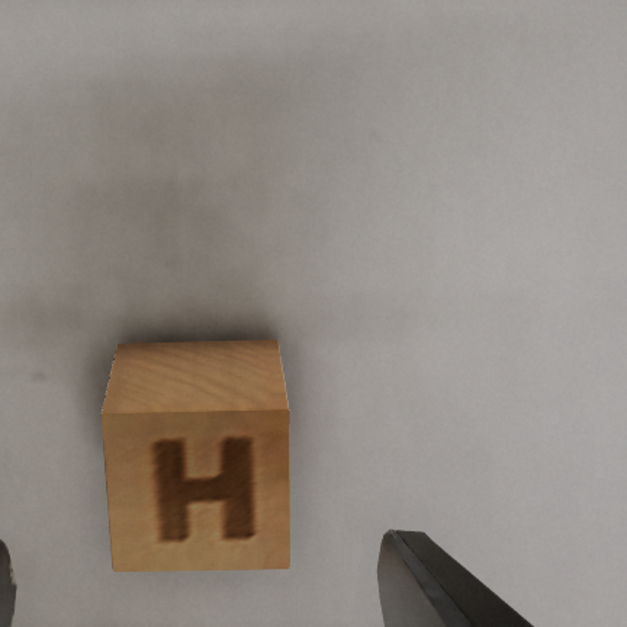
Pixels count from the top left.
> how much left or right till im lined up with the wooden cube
0.3 centimeters to the left
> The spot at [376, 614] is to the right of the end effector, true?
yes
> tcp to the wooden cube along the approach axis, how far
1.9 centimeters
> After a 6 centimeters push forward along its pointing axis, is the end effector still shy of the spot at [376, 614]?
no
